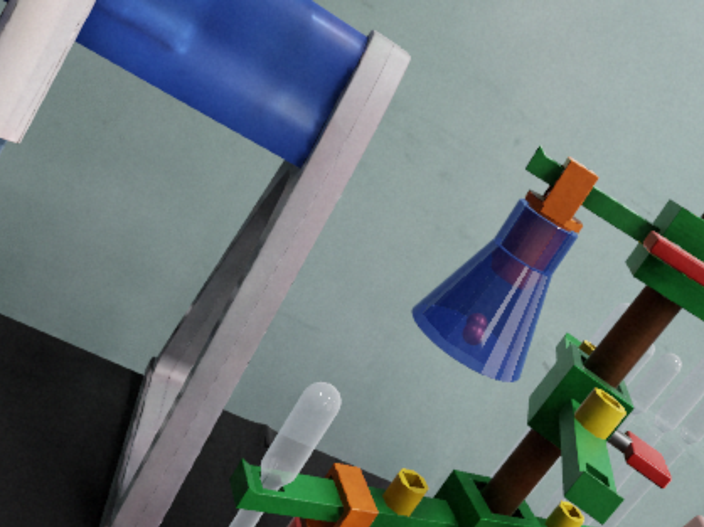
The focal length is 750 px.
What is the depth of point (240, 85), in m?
0.335
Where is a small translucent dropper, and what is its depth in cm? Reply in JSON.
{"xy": [290, 450], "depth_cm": 24.8}
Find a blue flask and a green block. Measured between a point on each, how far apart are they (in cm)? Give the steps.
Blue flask: at (501, 334), depth ≈ 27.8 cm
Green block: at (568, 406), depth ≈ 27.7 cm
Difference across the image ≈ 3.7 cm
Depth difference = 27.8 - 27.7 = 0.1 cm
Distance = √(difference across the image² + depth difference²) = √(3.7² + 0.1²) = 3.7 cm
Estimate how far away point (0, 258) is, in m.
0.745
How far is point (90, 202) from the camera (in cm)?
73.6
